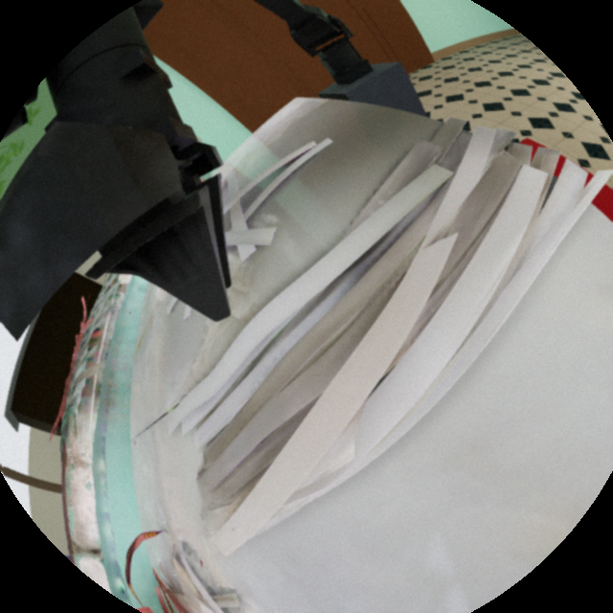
From the lens, the cream-white strip at (264, 502) is about 9.6 centimetres away.
From the lens, the white strip at (389, 209) is about 13.0 centimetres away.
From the lens, the spot at pixel (178, 421) is about 19.2 centimetres away.
From the lens, the greyish-taupe strip at (290, 403) is about 11.4 centimetres away.
From the lens, the spot at pixel (528, 279) is about 7.0 centimetres away.
From the lens, the spot at pixel (475, 228) is about 9.4 centimetres away.
The distance between the lens and the spot at pixel (493, 170) is 9.3 centimetres.
